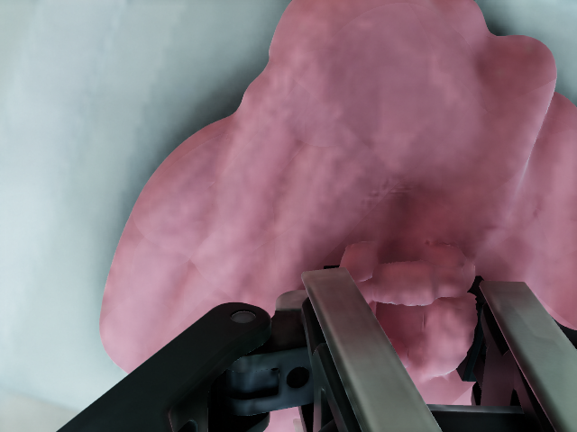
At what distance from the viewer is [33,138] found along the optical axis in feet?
0.524

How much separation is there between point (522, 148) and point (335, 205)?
49 millimetres

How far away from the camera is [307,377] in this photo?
0.123 meters

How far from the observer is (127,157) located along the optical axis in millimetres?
170

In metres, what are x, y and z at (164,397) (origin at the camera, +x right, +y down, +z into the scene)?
(-0.020, 0.030, 0.093)

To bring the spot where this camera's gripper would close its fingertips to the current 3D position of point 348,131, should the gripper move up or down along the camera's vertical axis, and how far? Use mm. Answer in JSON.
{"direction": "up", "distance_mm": 37}

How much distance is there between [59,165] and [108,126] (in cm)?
1.9

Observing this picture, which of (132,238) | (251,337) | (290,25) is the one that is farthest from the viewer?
(132,238)

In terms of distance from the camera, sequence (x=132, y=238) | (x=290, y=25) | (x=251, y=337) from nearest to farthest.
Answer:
(x=251, y=337), (x=290, y=25), (x=132, y=238)

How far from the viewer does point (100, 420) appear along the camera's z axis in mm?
87

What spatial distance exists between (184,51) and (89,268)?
0.245 ft

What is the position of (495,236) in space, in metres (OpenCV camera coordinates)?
(0.053, 0.005, 0.146)

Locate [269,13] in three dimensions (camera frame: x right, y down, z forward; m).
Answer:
(-0.005, -0.057, 0.159)

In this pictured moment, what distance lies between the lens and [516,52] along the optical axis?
0.487 ft

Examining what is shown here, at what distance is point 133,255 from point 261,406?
0.194 ft

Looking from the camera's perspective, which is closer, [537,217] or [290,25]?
[290,25]

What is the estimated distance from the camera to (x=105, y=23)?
0.155 metres

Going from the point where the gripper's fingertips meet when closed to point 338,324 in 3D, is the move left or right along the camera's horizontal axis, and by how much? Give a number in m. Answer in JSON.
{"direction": "left", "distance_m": 0.020}

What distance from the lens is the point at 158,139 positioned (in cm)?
16.8

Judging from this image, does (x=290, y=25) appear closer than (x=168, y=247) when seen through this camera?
Yes

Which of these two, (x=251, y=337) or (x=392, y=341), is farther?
(x=392, y=341)

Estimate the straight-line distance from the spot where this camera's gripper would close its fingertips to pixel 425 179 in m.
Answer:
0.037

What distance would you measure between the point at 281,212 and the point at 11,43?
0.082 metres

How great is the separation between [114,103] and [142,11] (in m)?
0.027

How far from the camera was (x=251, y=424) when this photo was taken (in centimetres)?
12.0

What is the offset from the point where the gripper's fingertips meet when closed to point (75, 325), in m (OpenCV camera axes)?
(-0.099, 0.019, 0.017)

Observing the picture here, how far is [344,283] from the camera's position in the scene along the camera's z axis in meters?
0.116
